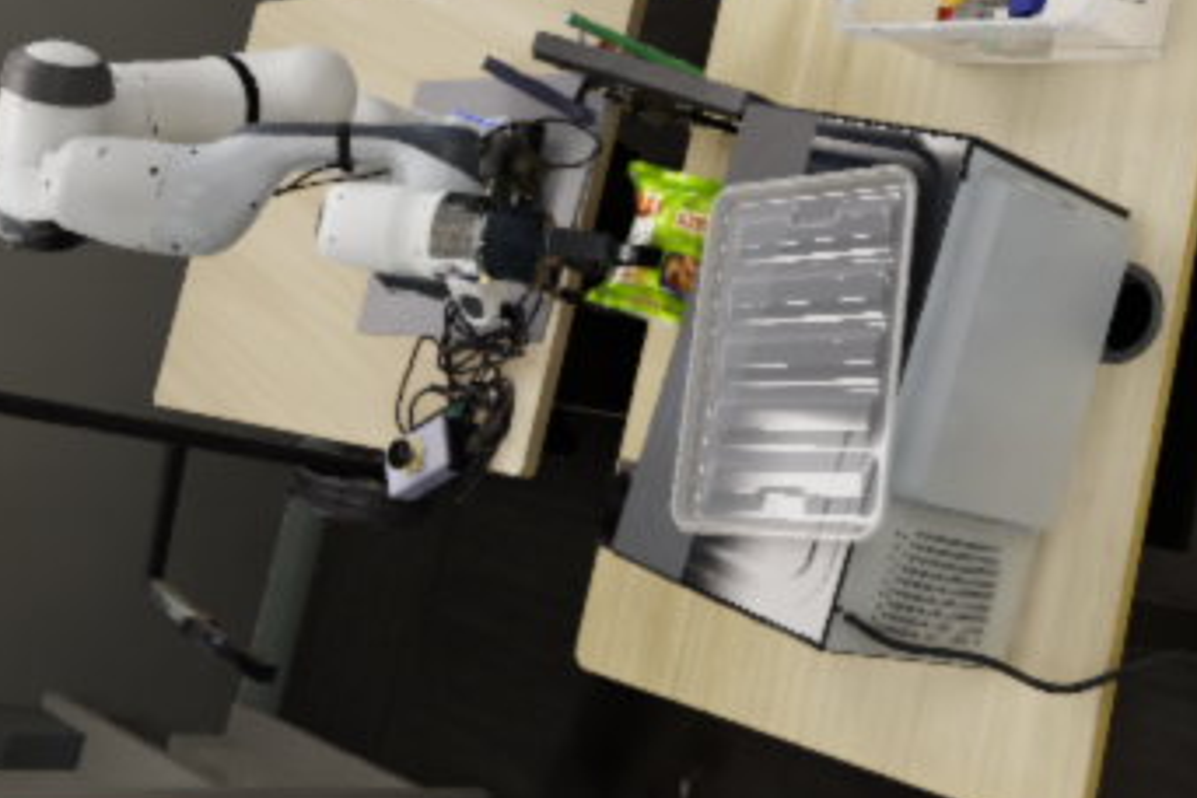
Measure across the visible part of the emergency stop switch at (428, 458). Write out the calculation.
Physical size ≈ 11.0 cm
Endpoints: (385, 458), (471, 458)
Size in the image = 471 − 385 = 86 px
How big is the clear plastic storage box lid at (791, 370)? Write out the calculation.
Physical size ≈ 30.8 cm
Endpoints: (775, 538), (811, 175)
Size in the image = √((811 − 775)² + (538 − 175)²) = 365 px
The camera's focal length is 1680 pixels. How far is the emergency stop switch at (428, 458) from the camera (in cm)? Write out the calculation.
Distance from the camera = focal length × physical size / size in the image = 1680 × 11.0 / 86 = 214.9 cm
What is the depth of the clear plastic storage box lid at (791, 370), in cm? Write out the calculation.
Distance from the camera = focal length × physical size / size in the image = 1680 × 30.8 / 365 = 141.8 cm
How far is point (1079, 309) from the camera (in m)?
1.451
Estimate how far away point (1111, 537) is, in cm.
146.7
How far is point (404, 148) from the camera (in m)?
1.708
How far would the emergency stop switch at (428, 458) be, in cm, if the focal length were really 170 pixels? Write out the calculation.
Distance from the camera = focal length × physical size / size in the image = 170 × 11.0 / 86 = 21.7 cm
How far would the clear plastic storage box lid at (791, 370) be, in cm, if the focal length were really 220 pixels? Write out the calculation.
Distance from the camera = focal length × physical size / size in the image = 220 × 30.8 / 365 = 18.6 cm
